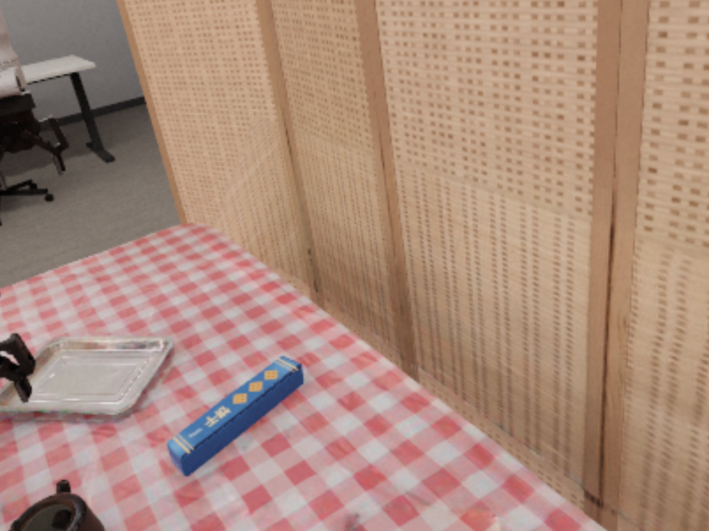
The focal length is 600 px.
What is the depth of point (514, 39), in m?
0.87
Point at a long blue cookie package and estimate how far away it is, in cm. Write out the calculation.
Location: (193, 440)
Edges: (169, 465), (299, 363)
Size in the image = sqrt((299 - 169)^2 + (465 - 363)^2) = 165 px
True size ≈ 22.2 cm
Distance = focal length * true size / size in the image = 600 * 22.2 / 165 = 80.7 cm
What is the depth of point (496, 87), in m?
0.93
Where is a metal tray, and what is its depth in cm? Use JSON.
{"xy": [78, 378], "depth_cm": 100.1}
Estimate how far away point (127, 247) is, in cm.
143.5
